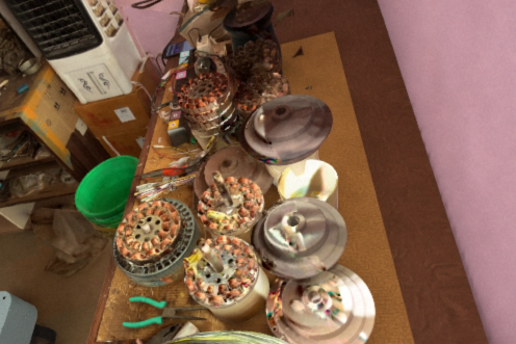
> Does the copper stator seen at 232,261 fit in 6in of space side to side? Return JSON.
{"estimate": true}
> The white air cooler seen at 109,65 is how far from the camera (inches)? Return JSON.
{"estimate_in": 55.7}
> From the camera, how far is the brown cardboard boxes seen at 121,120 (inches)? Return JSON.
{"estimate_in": 64.4}
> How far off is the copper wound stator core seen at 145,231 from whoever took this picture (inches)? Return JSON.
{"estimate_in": 27.4}
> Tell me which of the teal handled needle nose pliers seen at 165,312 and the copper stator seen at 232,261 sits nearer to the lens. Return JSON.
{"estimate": "copper stator"}
